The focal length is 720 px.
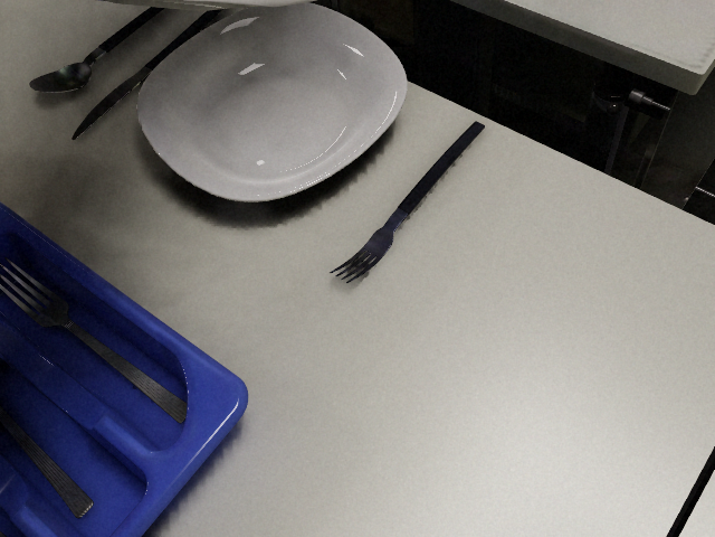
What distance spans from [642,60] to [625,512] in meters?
0.383

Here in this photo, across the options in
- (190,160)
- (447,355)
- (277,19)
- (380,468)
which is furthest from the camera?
(277,19)

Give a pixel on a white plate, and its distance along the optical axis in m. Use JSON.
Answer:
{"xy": [247, 73], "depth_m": 0.658}

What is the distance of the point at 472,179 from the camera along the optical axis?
1.904ft

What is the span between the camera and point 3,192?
62.1 cm

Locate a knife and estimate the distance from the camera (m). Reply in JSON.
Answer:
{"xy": [95, 112], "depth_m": 0.658}

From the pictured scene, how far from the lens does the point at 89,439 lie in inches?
19.42

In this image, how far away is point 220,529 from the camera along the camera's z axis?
45.5 cm

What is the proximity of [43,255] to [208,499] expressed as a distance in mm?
217

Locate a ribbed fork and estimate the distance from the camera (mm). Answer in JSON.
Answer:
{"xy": [173, 404], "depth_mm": 498}

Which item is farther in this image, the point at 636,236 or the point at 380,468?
the point at 636,236

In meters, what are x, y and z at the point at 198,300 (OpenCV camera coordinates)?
(-0.121, 0.024, 0.545)

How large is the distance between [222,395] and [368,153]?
251mm

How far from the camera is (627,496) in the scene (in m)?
0.442

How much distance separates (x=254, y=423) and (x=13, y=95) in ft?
1.382

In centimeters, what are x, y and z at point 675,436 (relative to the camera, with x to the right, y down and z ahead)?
(20.4, 10.8, 45.8)

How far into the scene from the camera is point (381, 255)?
0.548 meters

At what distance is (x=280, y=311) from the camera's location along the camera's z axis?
1.750 feet

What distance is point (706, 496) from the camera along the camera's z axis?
17.21 inches

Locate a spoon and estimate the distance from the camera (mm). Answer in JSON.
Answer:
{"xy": [60, 77], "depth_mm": 685}

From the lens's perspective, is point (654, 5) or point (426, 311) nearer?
point (426, 311)
